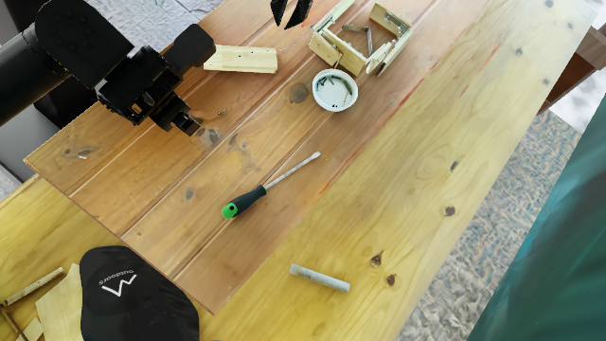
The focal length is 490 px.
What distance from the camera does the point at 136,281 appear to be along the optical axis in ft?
3.078

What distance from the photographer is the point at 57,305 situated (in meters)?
0.969

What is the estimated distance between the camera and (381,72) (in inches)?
44.28

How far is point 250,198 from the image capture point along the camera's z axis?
931 mm

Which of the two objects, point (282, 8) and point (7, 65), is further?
point (282, 8)

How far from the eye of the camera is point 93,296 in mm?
929

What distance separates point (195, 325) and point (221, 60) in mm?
554

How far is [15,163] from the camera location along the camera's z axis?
64.99 inches

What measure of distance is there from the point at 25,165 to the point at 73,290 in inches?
33.76

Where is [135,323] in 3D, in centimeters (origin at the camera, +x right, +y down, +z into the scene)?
(-30.6, 28.0, 90.5)

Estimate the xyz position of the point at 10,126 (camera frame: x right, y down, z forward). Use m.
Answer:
(-1.001, -0.151, 1.697)

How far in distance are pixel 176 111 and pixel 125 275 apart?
1.213 feet

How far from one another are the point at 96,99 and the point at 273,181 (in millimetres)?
1013

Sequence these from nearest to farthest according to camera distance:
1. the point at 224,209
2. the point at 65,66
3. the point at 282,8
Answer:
the point at 65,66, the point at 224,209, the point at 282,8

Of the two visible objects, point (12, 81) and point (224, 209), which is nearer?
point (12, 81)

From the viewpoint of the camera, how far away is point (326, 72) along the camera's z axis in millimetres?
1097

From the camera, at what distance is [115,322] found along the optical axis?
0.898 metres
